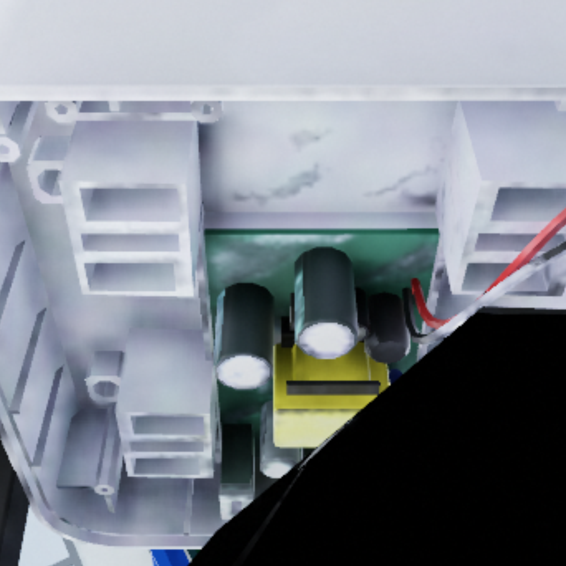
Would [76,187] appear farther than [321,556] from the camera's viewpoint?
Yes

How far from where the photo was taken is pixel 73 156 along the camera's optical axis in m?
0.095

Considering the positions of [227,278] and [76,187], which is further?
[227,278]

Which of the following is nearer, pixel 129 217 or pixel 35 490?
pixel 129 217

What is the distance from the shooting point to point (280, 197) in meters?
0.116

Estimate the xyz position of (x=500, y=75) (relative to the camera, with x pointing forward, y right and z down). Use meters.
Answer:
(0.079, 0.021, -0.020)

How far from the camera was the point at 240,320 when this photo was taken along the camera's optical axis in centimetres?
11.6

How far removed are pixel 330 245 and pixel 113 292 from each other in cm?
3.1

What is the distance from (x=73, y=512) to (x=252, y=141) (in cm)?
7.5

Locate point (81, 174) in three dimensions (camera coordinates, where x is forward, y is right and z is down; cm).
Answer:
(9.3, -2.3, -1.2)

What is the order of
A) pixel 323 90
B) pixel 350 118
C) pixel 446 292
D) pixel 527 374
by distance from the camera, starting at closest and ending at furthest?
pixel 527 374 < pixel 323 90 < pixel 350 118 < pixel 446 292

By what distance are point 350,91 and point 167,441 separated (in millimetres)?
72

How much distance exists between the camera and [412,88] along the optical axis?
78 mm

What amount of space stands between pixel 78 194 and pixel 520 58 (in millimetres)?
50

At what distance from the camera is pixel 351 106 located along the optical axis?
10.5cm

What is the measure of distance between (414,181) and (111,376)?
0.196ft

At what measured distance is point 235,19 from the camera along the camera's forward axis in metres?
0.087

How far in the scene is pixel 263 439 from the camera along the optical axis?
13.8cm

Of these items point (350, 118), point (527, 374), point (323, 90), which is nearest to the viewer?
point (527, 374)

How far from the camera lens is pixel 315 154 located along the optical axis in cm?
11.1

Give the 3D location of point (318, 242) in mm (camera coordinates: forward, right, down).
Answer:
(115, 5, -6)

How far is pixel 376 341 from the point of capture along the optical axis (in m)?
0.118

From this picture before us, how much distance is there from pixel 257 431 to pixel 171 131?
6.8 cm
